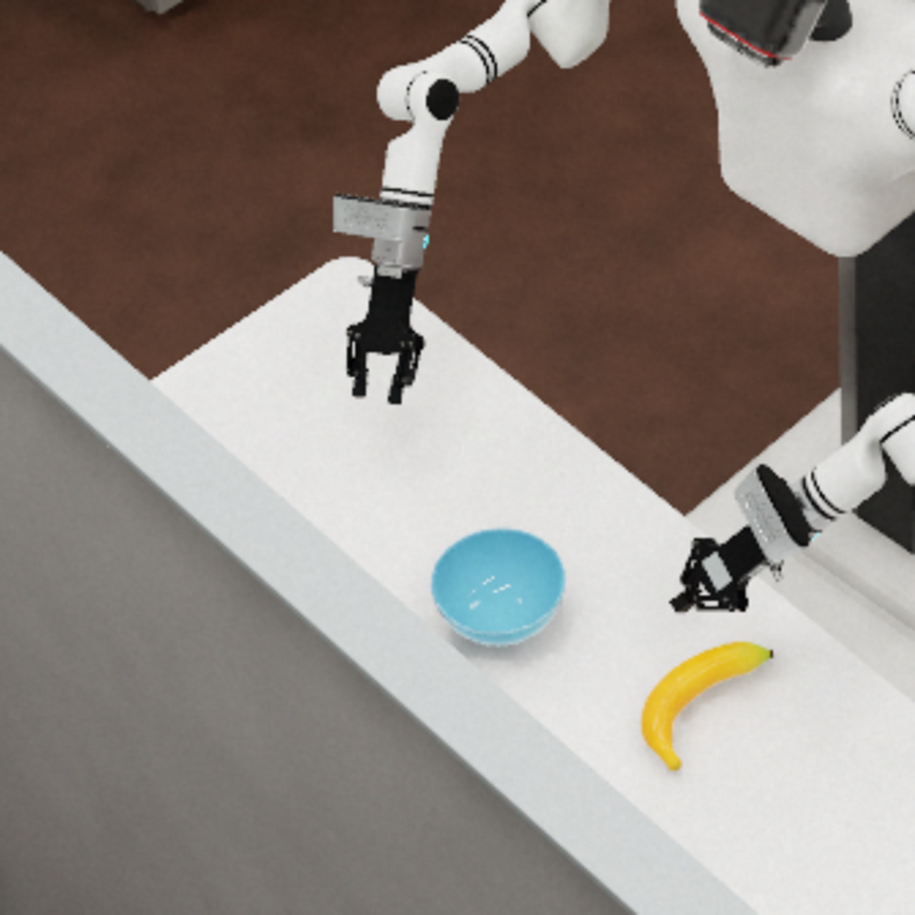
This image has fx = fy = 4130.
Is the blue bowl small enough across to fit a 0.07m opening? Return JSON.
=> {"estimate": false}
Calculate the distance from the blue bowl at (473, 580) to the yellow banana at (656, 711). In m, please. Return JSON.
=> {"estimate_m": 0.3}
